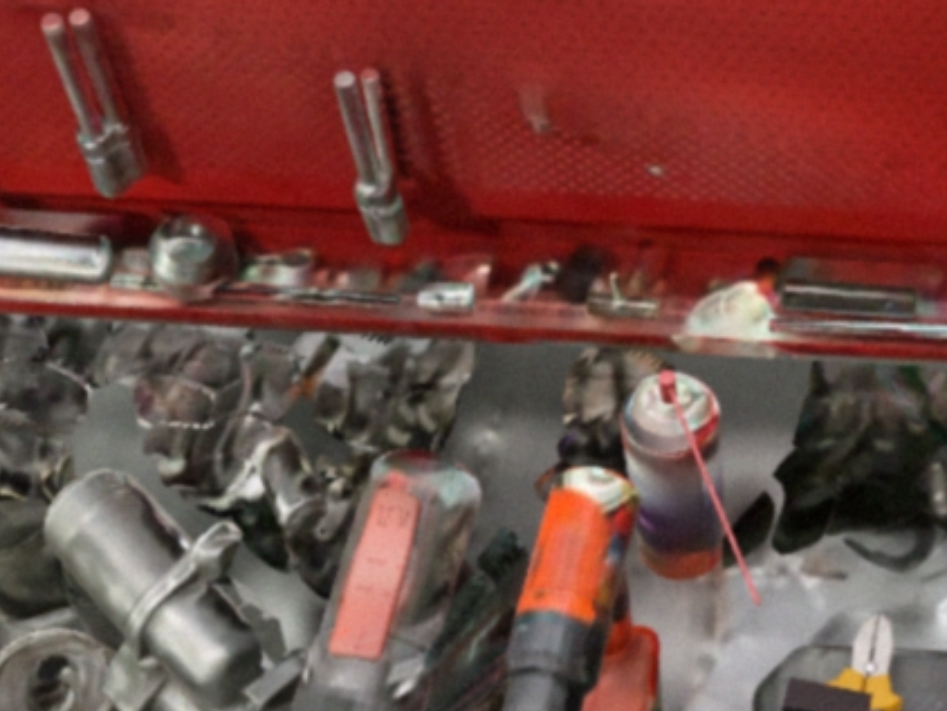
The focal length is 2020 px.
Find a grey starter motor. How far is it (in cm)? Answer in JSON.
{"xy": [236, 685], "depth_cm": 113.7}
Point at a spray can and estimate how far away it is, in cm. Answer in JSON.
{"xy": [660, 445], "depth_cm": 115.5}
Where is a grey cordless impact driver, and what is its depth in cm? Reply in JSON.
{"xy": [380, 644], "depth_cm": 103.6}
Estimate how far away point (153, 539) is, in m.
1.135
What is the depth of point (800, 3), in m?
1.076
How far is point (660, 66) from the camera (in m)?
1.130
